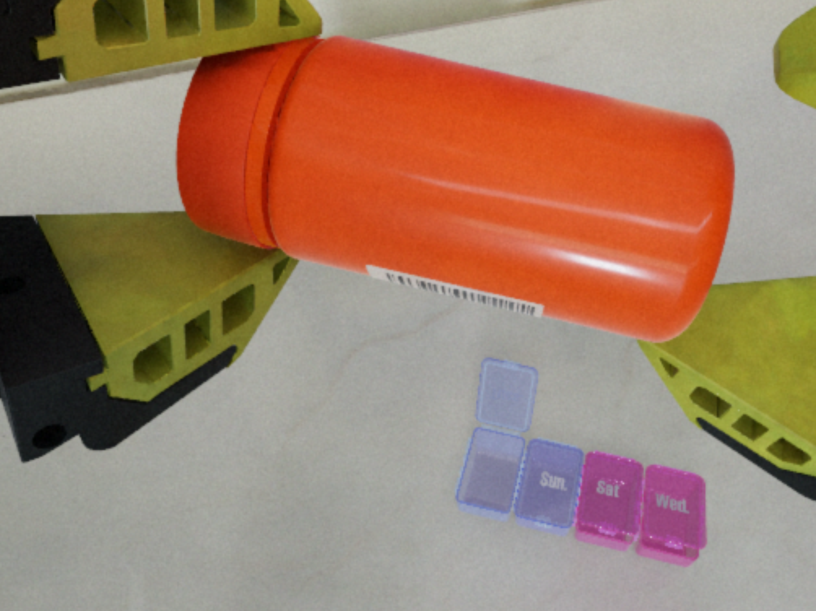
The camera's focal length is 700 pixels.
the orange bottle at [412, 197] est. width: 4.9 cm
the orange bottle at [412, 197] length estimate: 9.1 cm
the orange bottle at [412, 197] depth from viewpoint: 13.8 cm
